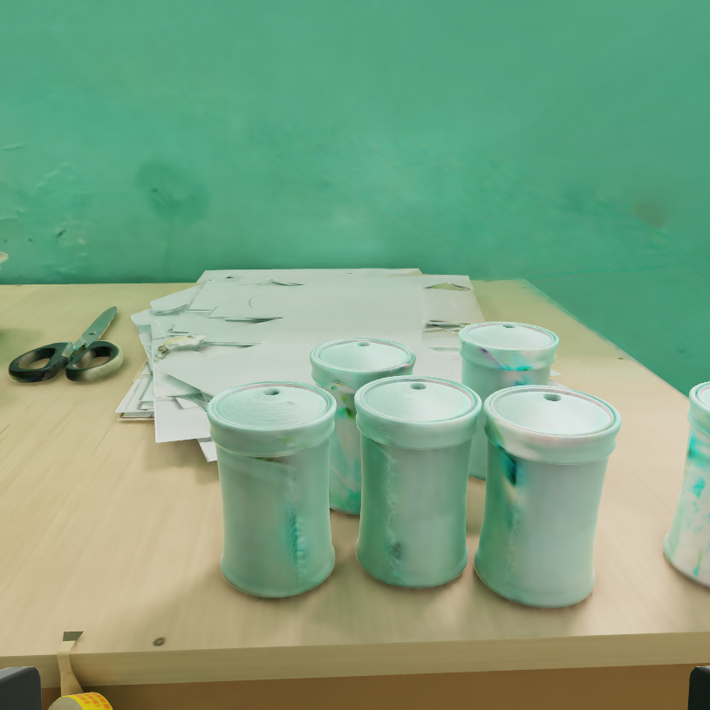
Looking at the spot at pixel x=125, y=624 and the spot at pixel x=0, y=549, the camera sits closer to the spot at pixel x=125, y=624.
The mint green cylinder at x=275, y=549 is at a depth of 10.5 inches.
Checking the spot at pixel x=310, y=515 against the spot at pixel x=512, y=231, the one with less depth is the spot at pixel x=310, y=515.
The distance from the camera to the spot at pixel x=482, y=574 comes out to 11.1 inches.
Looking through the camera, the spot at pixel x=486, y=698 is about 10.7 inches away.
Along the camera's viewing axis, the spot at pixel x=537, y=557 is 10.3 inches out.
